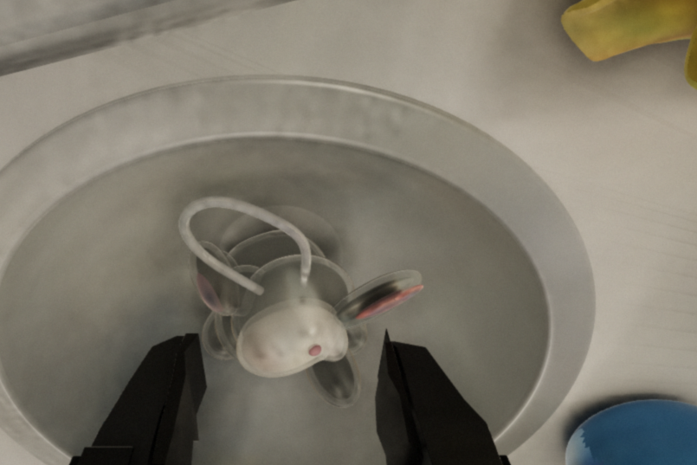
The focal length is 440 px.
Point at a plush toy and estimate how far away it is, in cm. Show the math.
Position in the image: (300, 303)
Edges: (252, 373), (307, 237)
Size in the image = √((307 − 252)² + (373 − 237)²) = 147 px
Physical size ≈ 4.0 cm
Depth = focal length × physical size / size in the image = 440 × 4.0 / 147 = 12.0 cm
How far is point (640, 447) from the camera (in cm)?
10.7
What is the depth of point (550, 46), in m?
0.070
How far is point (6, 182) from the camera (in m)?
0.081
